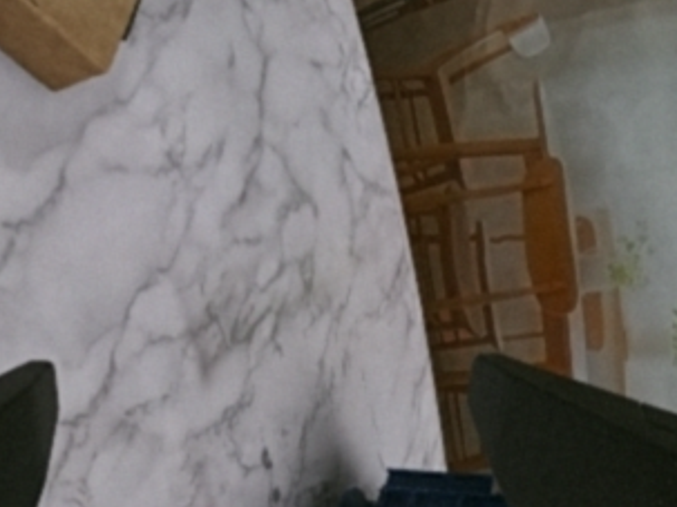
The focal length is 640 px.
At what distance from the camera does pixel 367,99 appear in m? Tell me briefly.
Looks like 0.525 m.
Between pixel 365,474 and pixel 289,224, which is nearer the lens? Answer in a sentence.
Pixel 289,224 is the nearer one.
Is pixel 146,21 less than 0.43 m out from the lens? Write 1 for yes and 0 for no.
1
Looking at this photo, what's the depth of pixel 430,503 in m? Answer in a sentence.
I'd say 0.354 m.
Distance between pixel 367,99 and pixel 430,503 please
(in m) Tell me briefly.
About 0.325 m apart.
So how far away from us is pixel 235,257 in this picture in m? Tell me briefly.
0.331 m or so.
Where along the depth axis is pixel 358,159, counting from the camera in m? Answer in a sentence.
The camera is 0.491 m from pixel 358,159.
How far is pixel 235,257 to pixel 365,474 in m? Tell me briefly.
0.213 m
